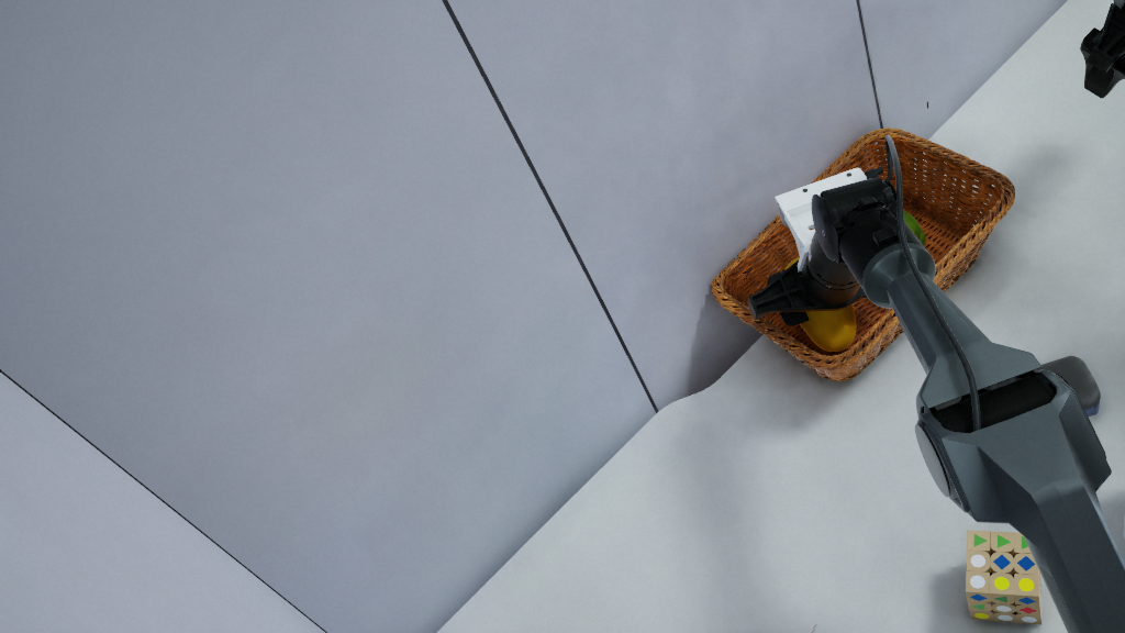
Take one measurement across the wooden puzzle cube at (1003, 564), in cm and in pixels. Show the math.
True span ≈ 7.7 cm
Edge pixels: (1002, 621), (1005, 532)
Span in pixels = sqrt((1005 - 1002)^2 + (621 - 532)^2) = 89 px
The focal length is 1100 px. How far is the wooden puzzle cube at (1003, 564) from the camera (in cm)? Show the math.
Distance = focal length * true span / span in pixels = 1100 * 7.7 / 89 = 95.2 cm
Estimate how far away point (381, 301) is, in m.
0.89
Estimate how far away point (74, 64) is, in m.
0.66
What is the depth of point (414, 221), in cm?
87.3
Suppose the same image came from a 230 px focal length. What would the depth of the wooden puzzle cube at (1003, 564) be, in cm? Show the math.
Distance = focal length * true span / span in pixels = 230 * 7.7 / 89 = 19.9 cm
